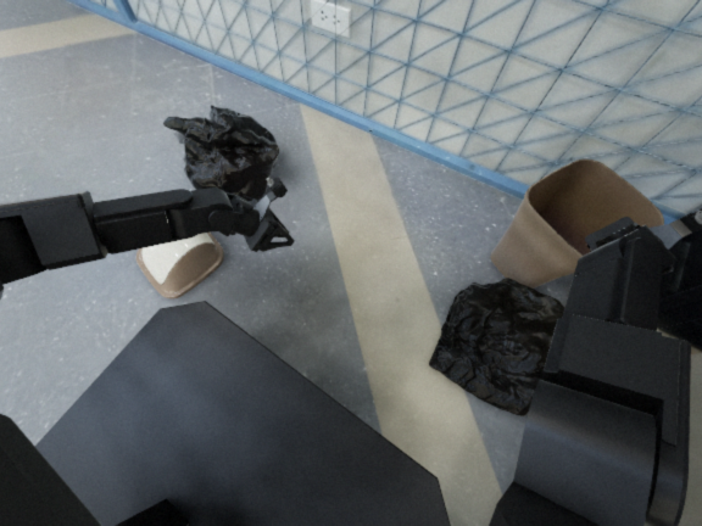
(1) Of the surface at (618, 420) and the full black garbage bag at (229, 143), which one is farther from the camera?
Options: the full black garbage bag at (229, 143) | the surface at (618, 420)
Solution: the full black garbage bag at (229, 143)
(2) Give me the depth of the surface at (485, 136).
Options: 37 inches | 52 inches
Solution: 37 inches
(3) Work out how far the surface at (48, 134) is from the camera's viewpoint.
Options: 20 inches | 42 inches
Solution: 42 inches
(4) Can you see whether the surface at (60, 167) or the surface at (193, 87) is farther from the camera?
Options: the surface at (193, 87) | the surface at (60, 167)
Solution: the surface at (193, 87)
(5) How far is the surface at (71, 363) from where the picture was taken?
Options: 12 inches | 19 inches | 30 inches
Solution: 30 inches
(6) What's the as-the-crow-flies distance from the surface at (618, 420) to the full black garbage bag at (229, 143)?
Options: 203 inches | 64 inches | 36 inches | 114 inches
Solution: 36 inches
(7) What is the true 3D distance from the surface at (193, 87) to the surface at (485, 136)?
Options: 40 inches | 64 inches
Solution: 40 inches
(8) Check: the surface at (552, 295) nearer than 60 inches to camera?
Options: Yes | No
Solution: Yes
